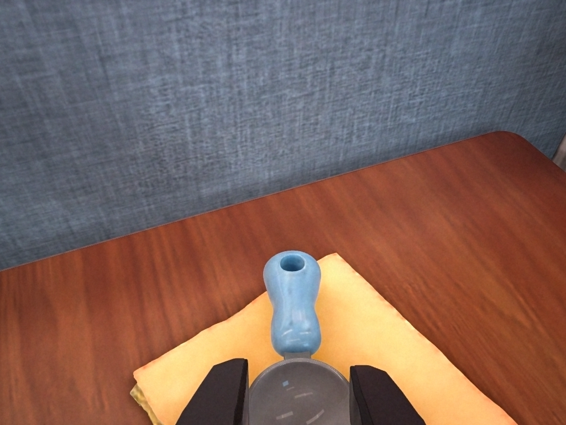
The distance from the camera to the blue grey utensil located at (295,390) comes out to 17.2 centimeters.
The estimated depth of the spot at pixel (258,403) from the camera is 16.4 centimeters.
Depth comparison of the spot at pixel (283,192) and the spot at pixel (74,402): the farther is the spot at pixel (283,192).
The depth of the spot at pixel (219,247) is 24.4 centimeters.
The spot at pixel (478,297) is at a depth of 22.2 centimeters.
The spot at pixel (478,297) lies at a distance from the blue grey utensil located at (295,390) of about 10.0 centimeters.
